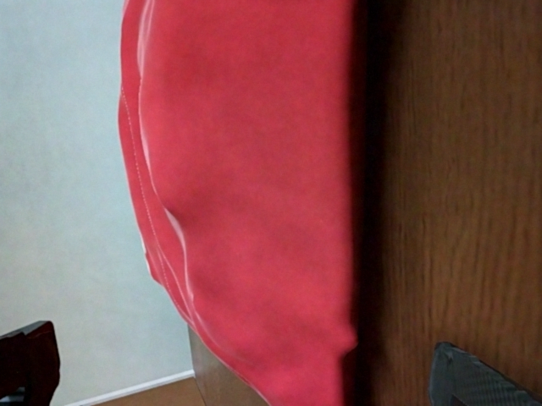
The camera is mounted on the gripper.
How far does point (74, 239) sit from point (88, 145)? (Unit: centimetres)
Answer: The direct distance between point (88, 145) and point (74, 239) works out to 9.9 cm.
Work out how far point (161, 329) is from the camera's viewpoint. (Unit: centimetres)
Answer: Point (161, 329) lies at roughly 51.8 cm from the camera.
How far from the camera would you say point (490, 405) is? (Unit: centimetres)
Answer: The photo places point (490, 405) at a depth of 7.6 cm.
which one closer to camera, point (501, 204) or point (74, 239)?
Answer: For point (501, 204) versus point (74, 239), closer to the camera is point (501, 204).
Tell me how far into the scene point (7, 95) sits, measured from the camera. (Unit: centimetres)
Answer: From the look of it, point (7, 95) is 43.1 cm from the camera.
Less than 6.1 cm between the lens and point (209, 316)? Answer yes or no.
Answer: No.
